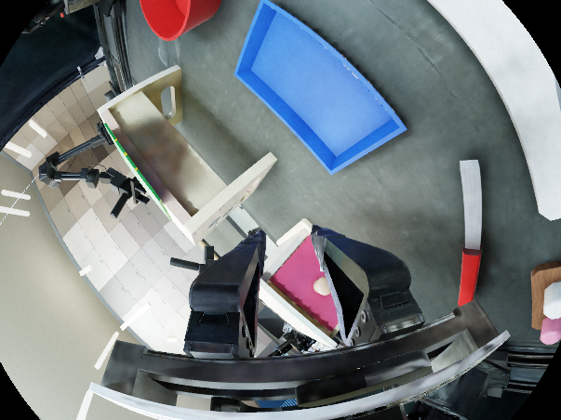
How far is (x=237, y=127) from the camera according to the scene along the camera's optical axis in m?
0.253

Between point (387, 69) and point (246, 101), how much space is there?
0.151m

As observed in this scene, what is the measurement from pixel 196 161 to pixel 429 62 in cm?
22.1

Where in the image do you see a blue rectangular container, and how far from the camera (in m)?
(308,62), 0.128 m

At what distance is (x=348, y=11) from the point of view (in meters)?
0.085

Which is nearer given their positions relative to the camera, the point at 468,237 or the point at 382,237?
the point at 468,237

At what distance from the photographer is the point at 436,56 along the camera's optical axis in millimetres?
73

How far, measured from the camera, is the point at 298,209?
292 millimetres

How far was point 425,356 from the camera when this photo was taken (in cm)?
4.0

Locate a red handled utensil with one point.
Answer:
[467, 177]

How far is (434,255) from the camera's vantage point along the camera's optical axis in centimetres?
16.7

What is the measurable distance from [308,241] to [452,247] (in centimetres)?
18.2

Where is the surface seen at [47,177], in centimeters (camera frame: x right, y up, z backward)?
(-72.2, 11.0, -38.0)

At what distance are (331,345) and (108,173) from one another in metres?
0.681

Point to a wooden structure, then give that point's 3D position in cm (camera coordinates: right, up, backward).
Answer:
(179, 165), at (-10.7, 4.7, -20.7)

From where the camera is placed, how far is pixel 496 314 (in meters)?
0.133

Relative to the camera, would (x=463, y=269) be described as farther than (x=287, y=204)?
No

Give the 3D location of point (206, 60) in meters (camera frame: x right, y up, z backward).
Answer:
(-0.084, 0.172, -0.195)

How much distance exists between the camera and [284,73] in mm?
149

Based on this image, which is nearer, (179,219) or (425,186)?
(425,186)
